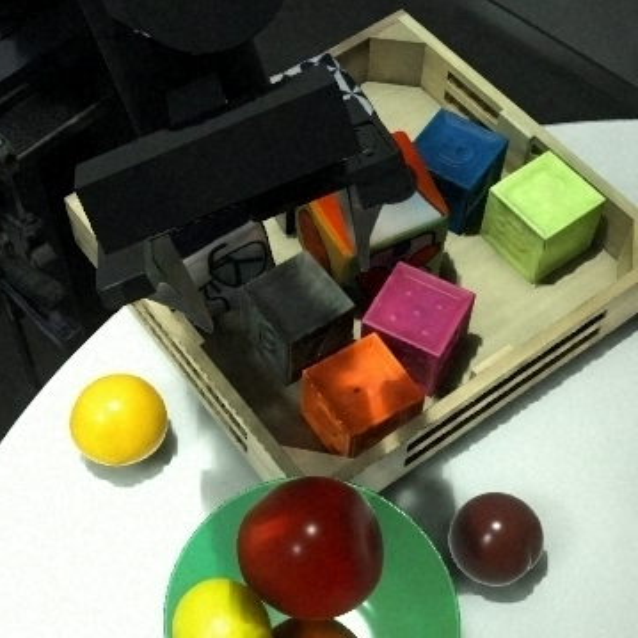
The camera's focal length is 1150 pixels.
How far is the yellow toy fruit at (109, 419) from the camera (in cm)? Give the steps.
Physical size ≈ 6.1 cm
Edge pixels: (69, 419), (167, 419)
Apparent size = 167 - 69 = 98 px
Depth = focal length × physical size / apparent size = 1150 × 6.1 / 98 = 71.6 cm
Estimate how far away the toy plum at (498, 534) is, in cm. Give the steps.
Physical size ≈ 5.4 cm
Edge pixels: (462, 571), (528, 504)
Apparent size = √((528 - 462)² + (571 - 504)²) = 94 px
Depth = focal length × physical size / apparent size = 1150 × 5.4 / 94 = 66.1 cm
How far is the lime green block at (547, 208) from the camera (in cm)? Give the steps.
Physical size ≈ 7.3 cm
Edge pixels: (502, 256), (578, 176)
Apparent size = √((578 - 502)² + (256 - 176)²) = 110 px
Depth = focal length × physical size / apparent size = 1150 × 7.3 / 110 = 76.3 cm
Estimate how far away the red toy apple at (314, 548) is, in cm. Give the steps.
Physical size ≈ 7.8 cm
Edge pixels: (236, 548), (383, 548)
Apparent size = 383 - 236 = 147 px
Depth = focal length × physical size / apparent size = 1150 × 7.8 / 147 = 61.0 cm
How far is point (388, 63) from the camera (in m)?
0.88
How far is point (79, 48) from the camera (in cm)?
89.1
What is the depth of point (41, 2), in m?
0.89
